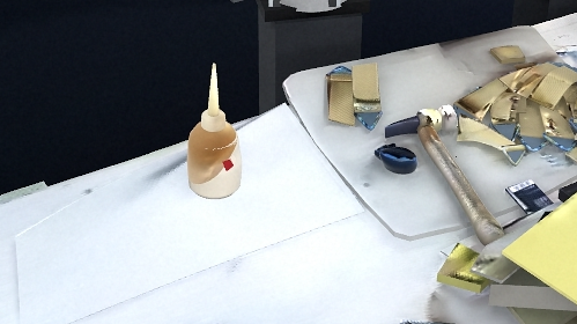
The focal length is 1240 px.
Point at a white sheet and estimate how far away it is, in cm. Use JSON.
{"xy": [132, 214], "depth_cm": 150.9}
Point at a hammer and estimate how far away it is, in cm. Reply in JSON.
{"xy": [473, 208], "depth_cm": 150.6}
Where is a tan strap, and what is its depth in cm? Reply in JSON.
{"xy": [507, 116], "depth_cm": 169.0}
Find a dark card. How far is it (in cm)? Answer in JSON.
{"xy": [524, 197], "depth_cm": 156.0}
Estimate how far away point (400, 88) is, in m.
1.767
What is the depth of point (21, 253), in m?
1.441
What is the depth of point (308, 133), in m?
1.674
